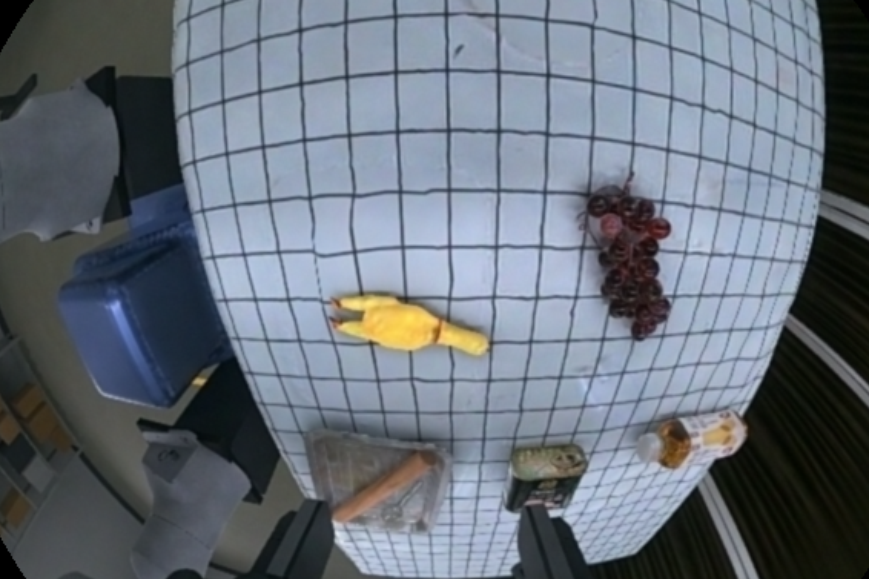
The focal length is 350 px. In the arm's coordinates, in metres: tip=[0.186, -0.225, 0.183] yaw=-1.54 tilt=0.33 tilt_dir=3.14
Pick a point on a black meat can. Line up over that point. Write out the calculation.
Black meat can: pixel (533, 476)
Where the gripper would land: (438, 272)
Offset right in the image ≈ 0.109 m
Offset up in the image ≈ -0.234 m
Image right, in the arm's axes = (cos(yaw), sin(yaw)) = (cos(-1.54), sin(-1.54)) = (0.031, -1.000)
Image up, in the arm's axes = (-sin(yaw), cos(yaw)) = (1.000, 0.031)
Move = offset right × image right + offset up × image up = 0.109 × (0.031, -1.000) + (-0.234) × (1.000, 0.031) = (-0.231, -0.116) m
Target = tip + move = (0.186, -0.225) + (-0.231, -0.116) = (-0.045, -0.341) m
Length of the move = √((-0.231)² + (-0.116)²) = 0.258 m
Lined up to begin with (within 0.02 m)? 0.258 ≥ 0.02, so no
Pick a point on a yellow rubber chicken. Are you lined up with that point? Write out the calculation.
Yellow rubber chicken: pixel (383, 327)
Where the gripper would land: (438, 272)
Offset right in the image ≈ -0.044 m
Offset up in the image ≈ -0.037 m
Image right, in the arm's axes = (cos(yaw), sin(yaw)) = (cos(-1.54), sin(-1.54)) = (0.031, -1.000)
Image up, in the arm's axes = (-sin(yaw), cos(yaw)) = (1.000, 0.031)
Move = offset right × image right + offset up × image up = -0.044 × (0.031, -1.000) + (-0.037) × (1.000, 0.031) = (-0.038, 0.043) m
Target = tip + move = (0.186, -0.225) + (-0.038, 0.043) = (0.148, -0.182) m
Length of the move = √((-0.038)² + 0.043²) = 0.057 m
Lined up (within 0.02 m)? 0.057 ≥ 0.02, so no
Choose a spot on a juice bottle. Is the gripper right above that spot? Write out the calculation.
Juice bottle: pixel (680, 436)
Where the gripper would land: (438, 272)
Offset right in the image ≈ 0.303 m
Offset up in the image ≈ -0.199 m
Image right, in the arm's axes = (cos(yaw), sin(yaw)) = (cos(-1.54), sin(-1.54)) = (0.031, -1.000)
Image up, in the arm's axes = (-sin(yaw), cos(yaw)) = (1.000, 0.031)
Move = offset right × image right + offset up × image up = 0.303 × (0.031, -1.000) + (-0.199) × (1.000, 0.031) = (-0.190, -0.309) m
Target = tip + move = (0.186, -0.225) + (-0.190, -0.309) = (-0.004, -0.534) m
Length of the move = √((-0.190)² + (-0.309)²) = 0.363 m
Lined up (within 0.02 m)? 0.363 ≥ 0.02, so no
